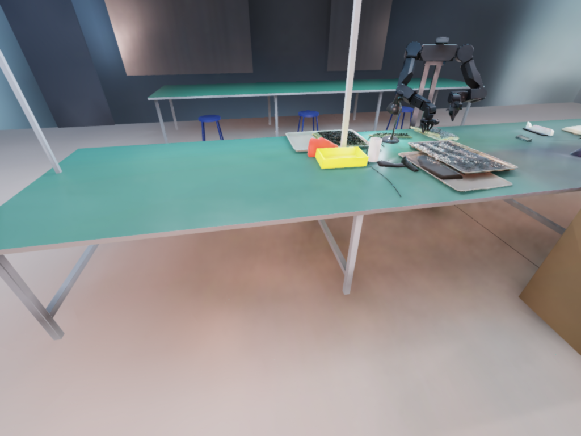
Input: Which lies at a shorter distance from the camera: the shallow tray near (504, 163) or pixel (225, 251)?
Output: The shallow tray near (504, 163).
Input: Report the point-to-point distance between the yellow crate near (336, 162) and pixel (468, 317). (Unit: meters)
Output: roughly 1.25 metres
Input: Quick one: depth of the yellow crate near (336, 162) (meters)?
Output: The yellow crate near (336, 162) sits about 1.70 metres away.
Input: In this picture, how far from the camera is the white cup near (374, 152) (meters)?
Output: Around 1.76 metres.
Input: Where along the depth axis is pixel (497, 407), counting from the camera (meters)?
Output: It's 1.26 metres away.
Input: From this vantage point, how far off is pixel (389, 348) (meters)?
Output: The camera is 1.50 metres from pixel (389, 348).
